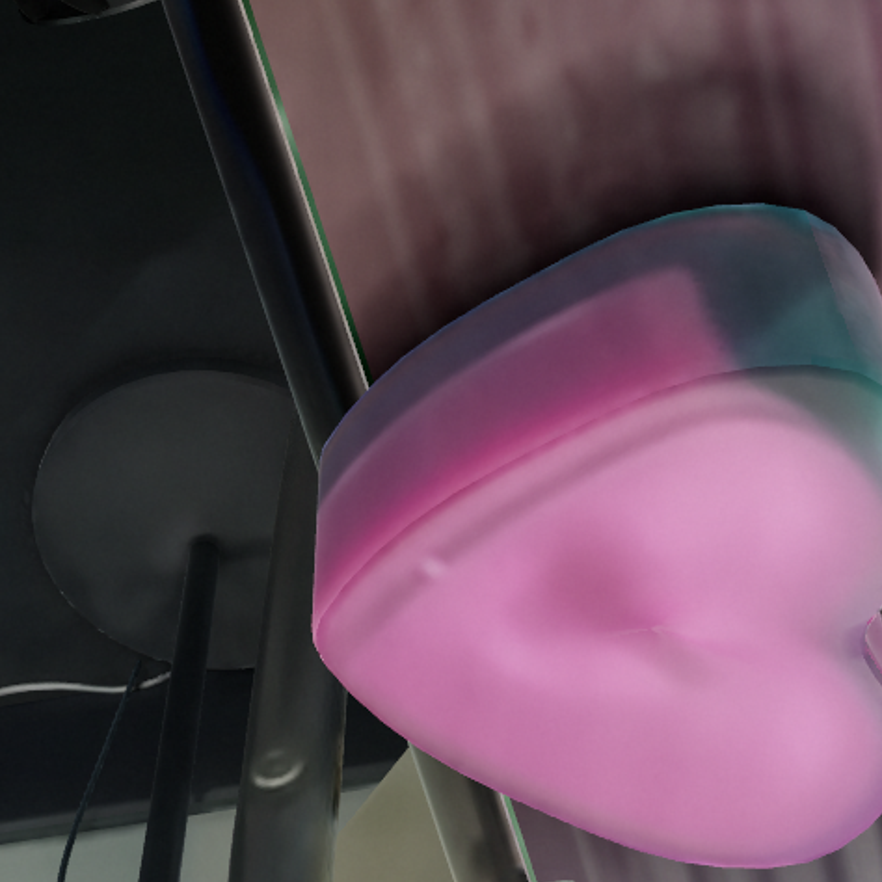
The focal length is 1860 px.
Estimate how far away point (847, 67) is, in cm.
13.6
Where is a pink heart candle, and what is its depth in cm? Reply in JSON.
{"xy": [767, 458], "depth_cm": 12.3}
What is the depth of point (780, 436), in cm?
12.2
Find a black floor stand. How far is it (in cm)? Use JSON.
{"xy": [125, 477], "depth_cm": 145.5}
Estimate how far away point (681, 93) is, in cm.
13.8
